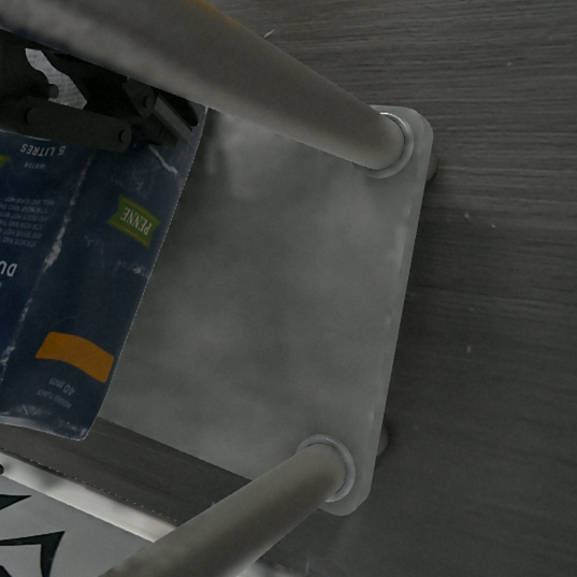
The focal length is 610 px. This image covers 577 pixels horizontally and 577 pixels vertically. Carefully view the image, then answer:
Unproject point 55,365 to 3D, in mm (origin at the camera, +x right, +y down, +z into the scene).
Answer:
(-95, 31, 249)

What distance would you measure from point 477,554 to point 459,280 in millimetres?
145

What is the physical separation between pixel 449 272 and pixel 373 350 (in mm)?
77

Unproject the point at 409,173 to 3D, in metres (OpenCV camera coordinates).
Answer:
(0.056, -0.053, 0.280)

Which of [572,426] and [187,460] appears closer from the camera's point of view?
[572,426]

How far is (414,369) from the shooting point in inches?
13.72

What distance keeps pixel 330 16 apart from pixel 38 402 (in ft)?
0.896

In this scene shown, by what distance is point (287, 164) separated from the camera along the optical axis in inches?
12.14

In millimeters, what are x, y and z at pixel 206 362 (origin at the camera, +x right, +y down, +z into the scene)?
(-45, 40, 335)

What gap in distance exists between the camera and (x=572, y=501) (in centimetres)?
31.4

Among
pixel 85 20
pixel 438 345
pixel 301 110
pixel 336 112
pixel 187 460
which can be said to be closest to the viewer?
pixel 85 20

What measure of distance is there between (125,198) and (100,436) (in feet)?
0.845

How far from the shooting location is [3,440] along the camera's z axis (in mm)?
511

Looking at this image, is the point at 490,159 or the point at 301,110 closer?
the point at 301,110

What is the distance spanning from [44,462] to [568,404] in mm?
385

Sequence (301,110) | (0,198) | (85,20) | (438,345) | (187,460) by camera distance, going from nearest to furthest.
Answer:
(85,20)
(301,110)
(0,198)
(438,345)
(187,460)

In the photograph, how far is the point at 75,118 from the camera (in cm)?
19.9

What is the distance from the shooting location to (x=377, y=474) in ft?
1.183

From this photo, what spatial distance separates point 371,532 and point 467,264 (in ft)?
0.537

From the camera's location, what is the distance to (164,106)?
24.7cm

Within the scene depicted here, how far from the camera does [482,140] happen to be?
0.327 meters

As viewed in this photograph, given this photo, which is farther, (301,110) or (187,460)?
(187,460)

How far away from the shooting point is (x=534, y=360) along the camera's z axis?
319mm
